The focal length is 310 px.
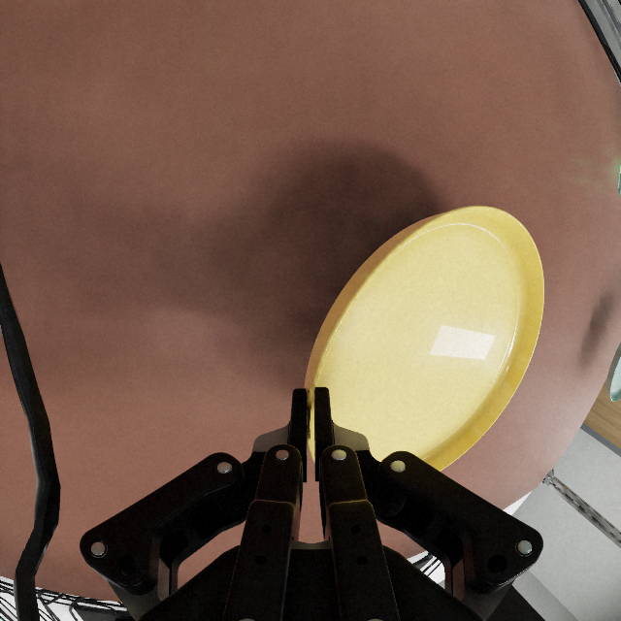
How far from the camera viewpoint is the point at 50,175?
0.385ft

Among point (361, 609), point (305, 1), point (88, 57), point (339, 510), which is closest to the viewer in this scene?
point (361, 609)

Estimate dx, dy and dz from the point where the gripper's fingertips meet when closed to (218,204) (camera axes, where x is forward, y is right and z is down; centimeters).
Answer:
(2.5, -5.2, -10.2)

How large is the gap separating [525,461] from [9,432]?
94.7 centimetres

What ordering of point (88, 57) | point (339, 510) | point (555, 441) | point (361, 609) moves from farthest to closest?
point (555, 441)
point (88, 57)
point (339, 510)
point (361, 609)

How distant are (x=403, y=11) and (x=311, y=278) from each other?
0.725 ft

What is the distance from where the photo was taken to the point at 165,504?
0.070 meters

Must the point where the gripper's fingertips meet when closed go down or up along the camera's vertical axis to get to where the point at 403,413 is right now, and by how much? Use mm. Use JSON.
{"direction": "down", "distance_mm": 20}

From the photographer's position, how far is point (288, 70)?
0.478ft

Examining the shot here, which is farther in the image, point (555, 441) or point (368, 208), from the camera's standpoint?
point (555, 441)

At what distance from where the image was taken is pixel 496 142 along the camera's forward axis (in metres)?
0.219

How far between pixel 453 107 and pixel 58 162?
27.4cm

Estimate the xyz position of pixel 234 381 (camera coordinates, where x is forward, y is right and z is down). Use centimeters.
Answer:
(20.5, -5.2, 4.9)

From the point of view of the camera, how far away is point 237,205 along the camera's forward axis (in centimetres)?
16.6

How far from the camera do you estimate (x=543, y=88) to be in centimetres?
22.1

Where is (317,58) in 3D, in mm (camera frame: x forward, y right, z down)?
(148, 4, -155)

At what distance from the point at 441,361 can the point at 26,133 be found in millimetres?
279

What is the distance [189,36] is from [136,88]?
4.3 cm

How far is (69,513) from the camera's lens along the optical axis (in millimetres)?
187

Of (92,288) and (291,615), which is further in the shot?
(92,288)

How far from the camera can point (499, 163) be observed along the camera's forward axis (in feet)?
0.748

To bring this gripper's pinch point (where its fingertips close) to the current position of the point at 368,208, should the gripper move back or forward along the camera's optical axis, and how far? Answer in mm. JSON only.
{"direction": "forward", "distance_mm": 60}

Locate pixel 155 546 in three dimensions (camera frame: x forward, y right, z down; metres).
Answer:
(0.060, -0.042, 0.064)

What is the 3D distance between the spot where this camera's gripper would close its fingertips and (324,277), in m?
0.092

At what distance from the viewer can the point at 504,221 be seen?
140 mm

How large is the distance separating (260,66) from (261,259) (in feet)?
0.389

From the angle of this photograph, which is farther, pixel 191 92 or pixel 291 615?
pixel 191 92
